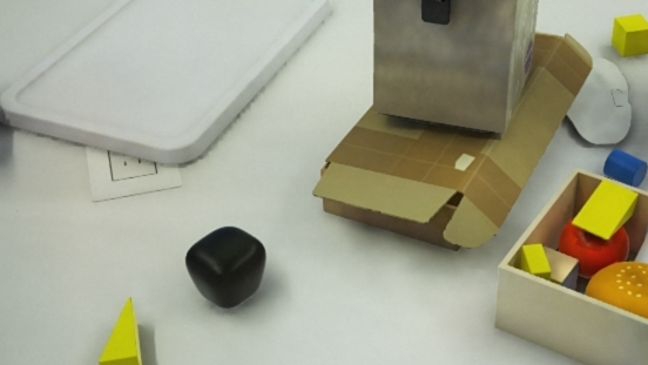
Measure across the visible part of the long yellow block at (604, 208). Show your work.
Physical size ≈ 3.2 cm
Opposite edges: (589, 197), (624, 223)
Size in pixels = √((624 − 589)² + (223 − 197)²) = 44 px
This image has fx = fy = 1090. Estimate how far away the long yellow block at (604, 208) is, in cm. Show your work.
Distance = focal length × physical size ÷ size in pixels = 1090 × 3.2 ÷ 44 = 79.3 cm
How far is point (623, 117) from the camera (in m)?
1.000
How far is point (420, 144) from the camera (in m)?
0.884
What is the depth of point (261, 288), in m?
0.825
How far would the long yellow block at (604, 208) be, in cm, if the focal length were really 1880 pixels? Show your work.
Distance = focal length × physical size ÷ size in pixels = 1880 × 3.2 ÷ 44 = 136.7 cm
